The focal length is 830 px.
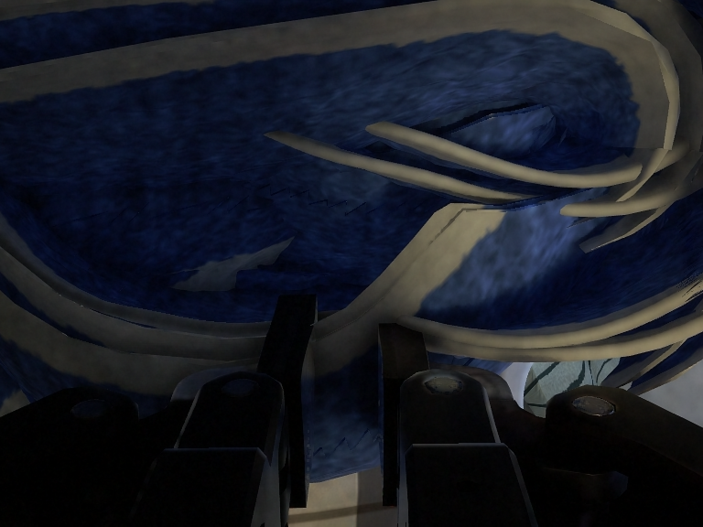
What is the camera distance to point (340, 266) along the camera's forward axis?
197mm

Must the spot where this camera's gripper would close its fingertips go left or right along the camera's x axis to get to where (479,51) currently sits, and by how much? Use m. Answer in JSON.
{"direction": "right", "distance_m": 0.019}

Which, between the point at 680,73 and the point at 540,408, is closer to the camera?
the point at 680,73

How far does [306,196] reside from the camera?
171 mm

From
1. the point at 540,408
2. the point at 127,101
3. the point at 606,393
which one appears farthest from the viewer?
the point at 540,408

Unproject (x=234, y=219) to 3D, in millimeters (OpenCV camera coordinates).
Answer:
(-25, -9, 177)

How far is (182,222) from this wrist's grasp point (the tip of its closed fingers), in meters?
0.046

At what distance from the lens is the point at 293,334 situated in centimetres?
13.4

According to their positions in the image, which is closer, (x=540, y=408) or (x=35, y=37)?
(x=35, y=37)

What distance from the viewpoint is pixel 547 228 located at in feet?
0.437

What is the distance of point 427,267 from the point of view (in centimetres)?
13.6

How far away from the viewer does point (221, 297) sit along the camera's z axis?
19.5cm

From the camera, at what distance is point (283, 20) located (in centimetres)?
12.1

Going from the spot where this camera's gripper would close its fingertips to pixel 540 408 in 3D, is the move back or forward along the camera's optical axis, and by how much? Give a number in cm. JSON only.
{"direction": "forward", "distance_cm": 74.5}

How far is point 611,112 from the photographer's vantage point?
132 mm

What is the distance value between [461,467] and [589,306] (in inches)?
2.50

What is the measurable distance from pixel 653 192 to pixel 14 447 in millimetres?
95

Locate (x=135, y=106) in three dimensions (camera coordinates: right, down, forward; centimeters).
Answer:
(-3.3, -2.4, 12.9)

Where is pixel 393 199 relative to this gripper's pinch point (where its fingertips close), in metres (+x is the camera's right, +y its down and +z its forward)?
(0.009, -0.028, 0.011)

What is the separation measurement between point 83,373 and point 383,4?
7.1 cm

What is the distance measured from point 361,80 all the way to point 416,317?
0.039 m

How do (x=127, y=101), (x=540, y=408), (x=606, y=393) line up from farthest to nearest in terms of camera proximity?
(x=540, y=408) → (x=127, y=101) → (x=606, y=393)

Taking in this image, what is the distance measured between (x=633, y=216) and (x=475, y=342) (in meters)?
0.033

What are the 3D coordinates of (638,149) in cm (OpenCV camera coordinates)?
(4.4, -1.8, 12.7)

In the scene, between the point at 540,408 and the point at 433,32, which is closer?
the point at 433,32

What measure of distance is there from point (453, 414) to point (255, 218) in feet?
0.287

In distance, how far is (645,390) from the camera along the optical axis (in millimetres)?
117
